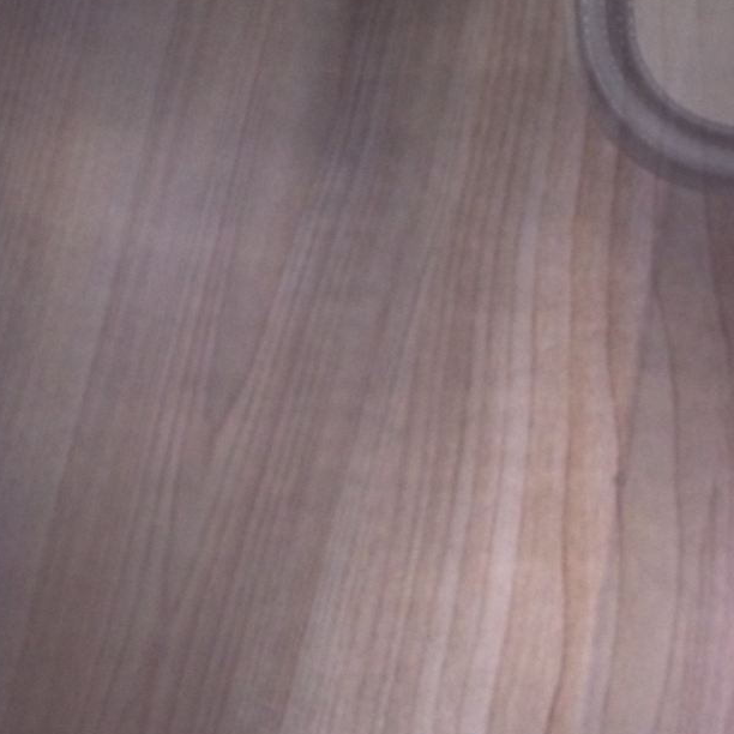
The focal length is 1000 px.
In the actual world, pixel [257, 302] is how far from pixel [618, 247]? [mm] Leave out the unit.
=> 103
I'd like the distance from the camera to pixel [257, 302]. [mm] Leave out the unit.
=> 285
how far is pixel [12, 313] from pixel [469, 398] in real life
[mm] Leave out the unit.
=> 134
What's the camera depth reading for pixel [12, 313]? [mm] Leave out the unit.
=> 287
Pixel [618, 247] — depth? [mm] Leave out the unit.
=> 283
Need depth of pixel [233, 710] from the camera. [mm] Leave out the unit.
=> 274
